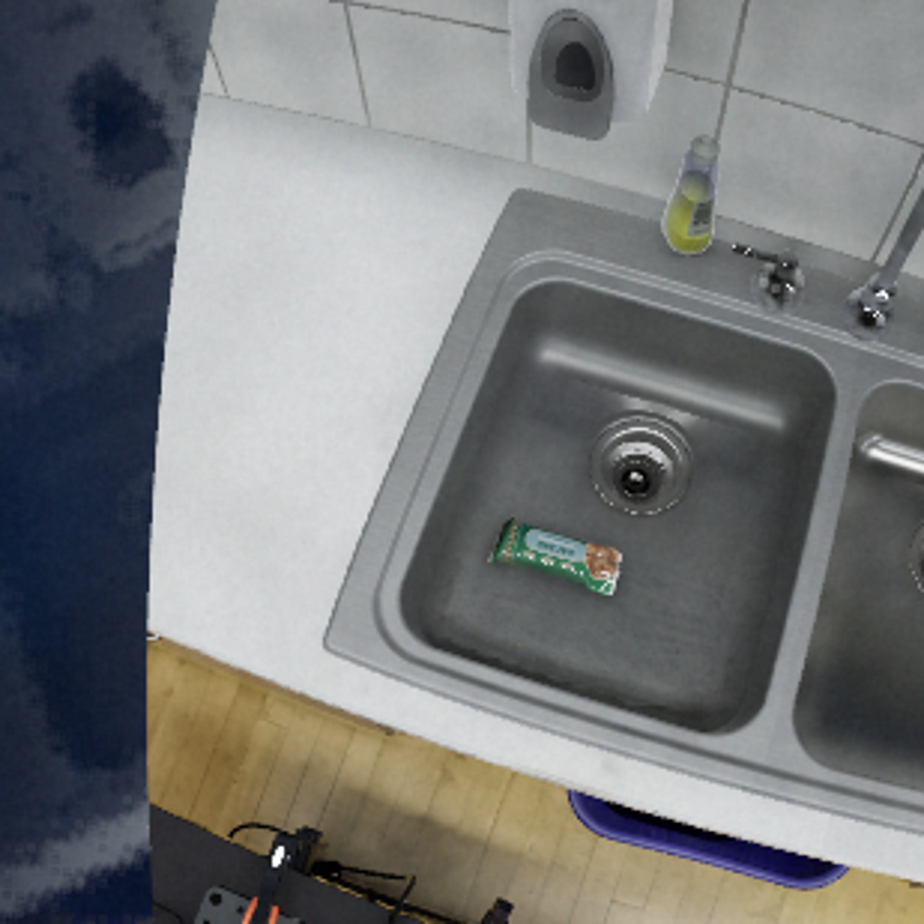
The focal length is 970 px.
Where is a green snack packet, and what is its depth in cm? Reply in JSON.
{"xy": [581, 560], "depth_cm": 100.2}
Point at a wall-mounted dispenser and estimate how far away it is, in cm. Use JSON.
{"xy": [575, 109], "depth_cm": 82.3}
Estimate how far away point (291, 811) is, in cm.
156.9
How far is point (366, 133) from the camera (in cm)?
111.1
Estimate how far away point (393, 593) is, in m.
0.88
